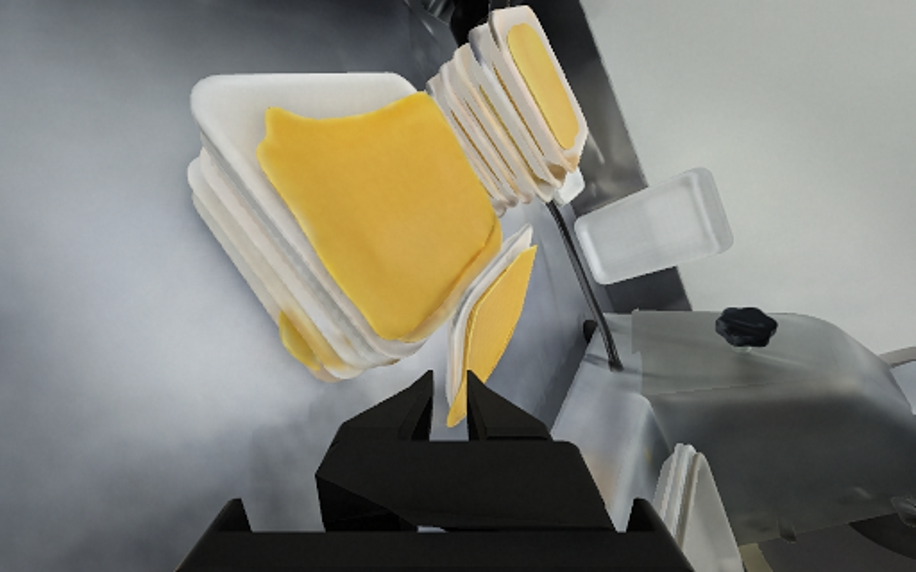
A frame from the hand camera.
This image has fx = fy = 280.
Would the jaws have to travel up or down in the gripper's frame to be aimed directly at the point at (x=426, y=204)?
up
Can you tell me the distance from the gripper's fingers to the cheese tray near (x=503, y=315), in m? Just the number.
0.120
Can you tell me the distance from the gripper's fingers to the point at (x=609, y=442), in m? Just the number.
0.174
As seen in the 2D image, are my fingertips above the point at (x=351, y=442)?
yes
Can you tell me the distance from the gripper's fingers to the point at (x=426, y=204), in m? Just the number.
0.103
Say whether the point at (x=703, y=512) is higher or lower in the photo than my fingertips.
lower
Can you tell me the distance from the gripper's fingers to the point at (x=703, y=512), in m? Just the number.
0.257
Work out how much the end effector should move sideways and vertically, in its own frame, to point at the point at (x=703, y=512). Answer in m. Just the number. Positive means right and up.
[0.207, -0.149]
